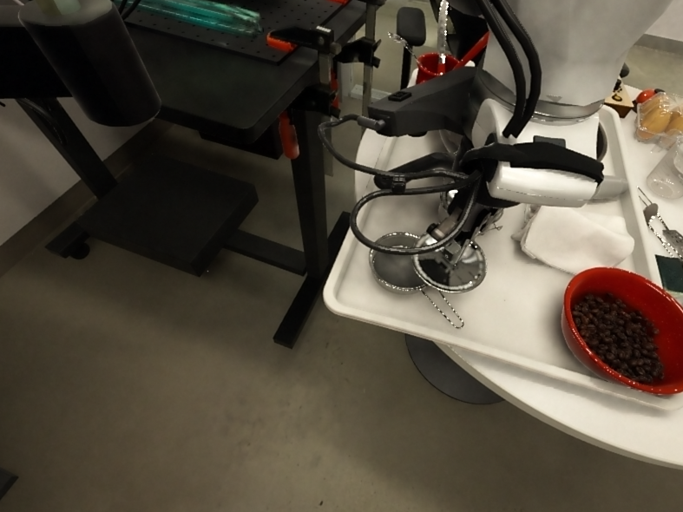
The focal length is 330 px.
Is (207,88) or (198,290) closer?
(207,88)

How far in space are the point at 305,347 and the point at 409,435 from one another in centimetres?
44.3

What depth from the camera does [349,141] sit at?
6.047 feet

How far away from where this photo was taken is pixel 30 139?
1296mm

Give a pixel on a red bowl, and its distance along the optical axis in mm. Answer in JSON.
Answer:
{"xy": [674, 337], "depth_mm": 376}

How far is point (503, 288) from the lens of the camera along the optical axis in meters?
0.455

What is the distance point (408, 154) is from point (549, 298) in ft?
1.152

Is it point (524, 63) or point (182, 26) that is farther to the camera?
point (182, 26)

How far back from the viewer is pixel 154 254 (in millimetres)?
1162

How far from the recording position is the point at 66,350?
1.160 meters

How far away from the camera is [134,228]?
1183 millimetres

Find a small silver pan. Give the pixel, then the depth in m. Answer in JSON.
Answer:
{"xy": [396, 280], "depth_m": 0.460}

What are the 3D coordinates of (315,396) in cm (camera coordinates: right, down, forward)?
(-7.7, 46.0, 106.3)

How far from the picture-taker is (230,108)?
1.426ft

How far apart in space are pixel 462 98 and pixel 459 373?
100.8 cm

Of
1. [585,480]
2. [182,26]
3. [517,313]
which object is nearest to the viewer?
[517,313]

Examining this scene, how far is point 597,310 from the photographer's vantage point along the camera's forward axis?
0.403m

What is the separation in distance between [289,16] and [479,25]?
1021 millimetres

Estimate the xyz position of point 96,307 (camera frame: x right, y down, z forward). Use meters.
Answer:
(-0.867, 0.192, 1.252)
